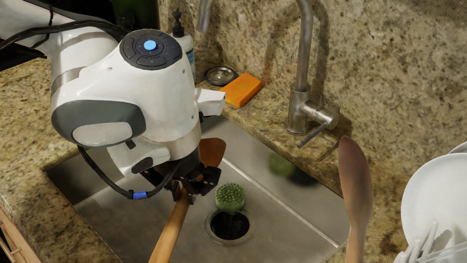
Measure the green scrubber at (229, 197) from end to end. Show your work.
True size ≈ 6.2 cm
Opposite edges: (215, 197), (244, 197)
Size in pixels = 244 − 215 = 29 px
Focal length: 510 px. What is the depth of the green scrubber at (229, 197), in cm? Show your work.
Distance = focal length × true size / size in pixels = 510 × 6.2 / 29 = 109.0 cm
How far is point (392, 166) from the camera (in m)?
0.99
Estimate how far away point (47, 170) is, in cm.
101.2
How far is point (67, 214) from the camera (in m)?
0.90
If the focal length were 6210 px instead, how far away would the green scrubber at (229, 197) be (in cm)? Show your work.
Distance = focal length × true size / size in pixels = 6210 × 6.2 / 29 = 1327.7 cm
